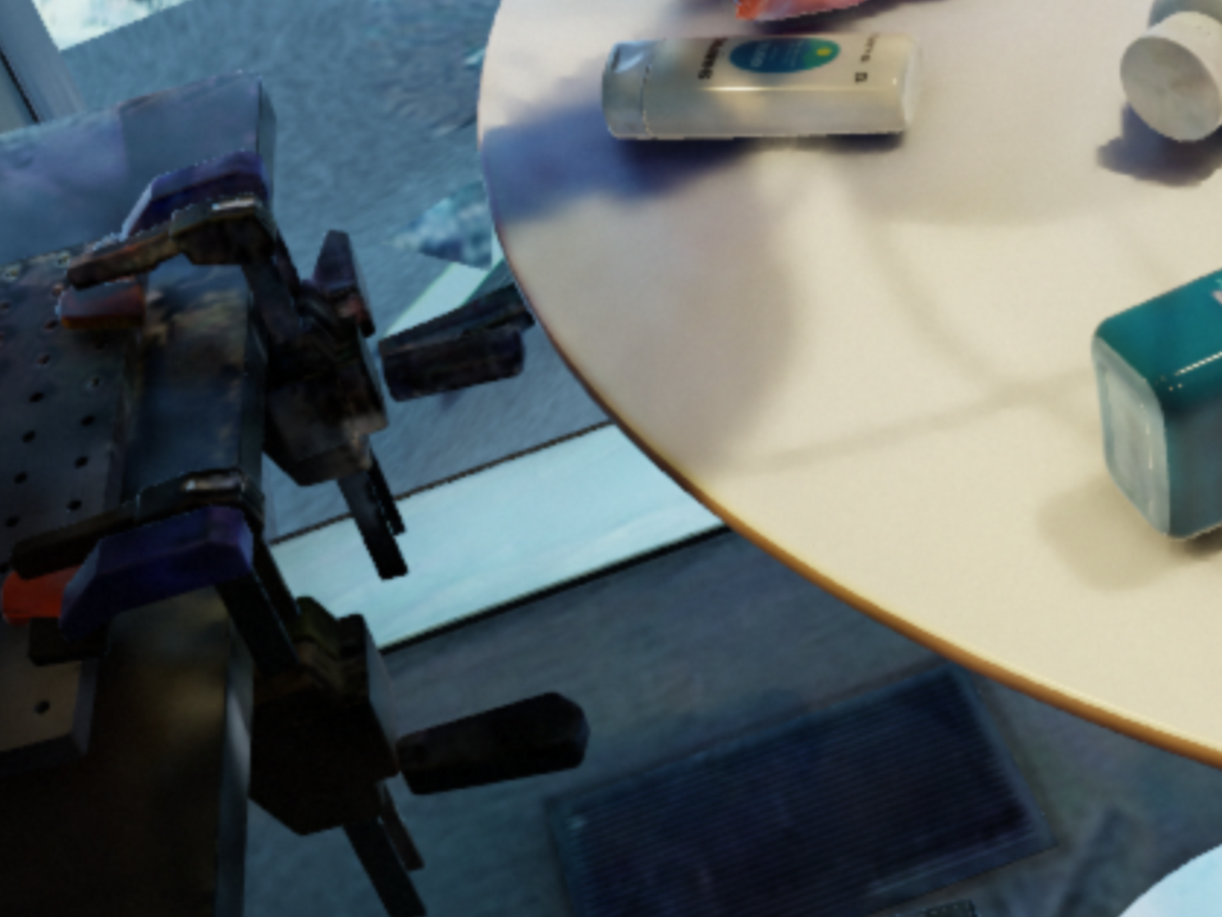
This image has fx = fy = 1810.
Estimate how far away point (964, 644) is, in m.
0.47
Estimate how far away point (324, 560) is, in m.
2.12
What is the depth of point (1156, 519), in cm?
47.4
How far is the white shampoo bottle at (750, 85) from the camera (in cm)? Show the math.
True span ≈ 10.2 cm
Edge pixels: (643, 88), (921, 82)
Span in pixels = sqrt((921 - 643)^2 + (88 - 82)^2) = 278 px
Distance = focal length * true span / span in pixels = 1810 * 10.2 / 278 = 66.4 cm
